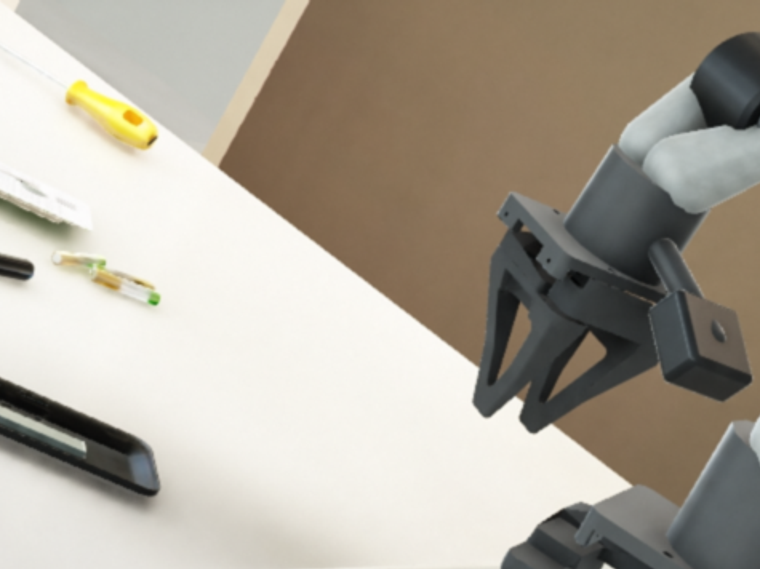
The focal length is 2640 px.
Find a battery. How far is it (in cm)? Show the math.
Pixel: (101, 280)
Opposite edges: (91, 273), (159, 300)
Size in pixels = √((159 − 91)² + (300 − 273)²) = 73 px
Actual size ≈ 4.2 cm
Distance from the camera = focal length × actual size ÷ size in pixels = 2640 × 4.2 ÷ 73 = 151.9 cm
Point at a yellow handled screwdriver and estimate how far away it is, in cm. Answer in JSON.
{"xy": [116, 122], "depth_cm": 174.2}
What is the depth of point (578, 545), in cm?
92.4
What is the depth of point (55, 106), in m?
1.748
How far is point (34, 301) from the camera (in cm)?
136.9
